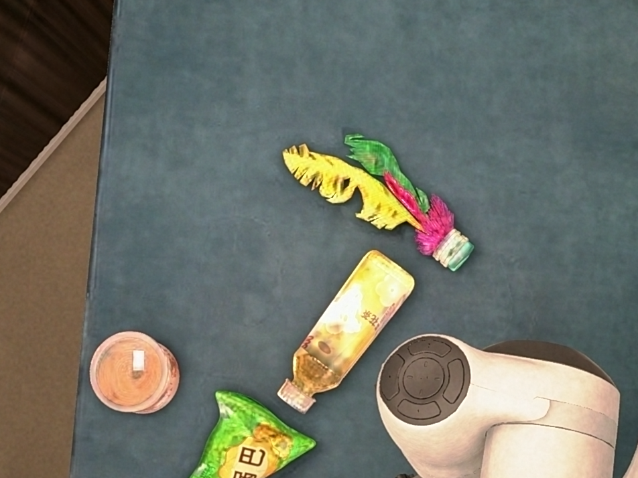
Taking depth into account, what's the distance between the yellow drink bottle at (338,323) and pixel (275,335)? Round it.
Around 0.1m

Which is the more distant of pixel (570,359) and pixel (175,1)?
Pixel (175,1)

Pick the farther one: pixel (467,402) or the colourful feather shuttlecock at (376,201).
The colourful feather shuttlecock at (376,201)

What's the camera depth reading for the yellow drink bottle at (338,323)? Round it.
Around 1.2m

Determine whether pixel (411,67) is located at a distance greater than 2m from the camera. Yes or no?
No

depth of pixel (305,136)
Round it.
Around 1.3m

What's the depth of pixel (103,446) in this frame? Round it.
Around 1.3m

Estimate the distance from the camera to pixel (275,335). Round it.
Around 1.3m

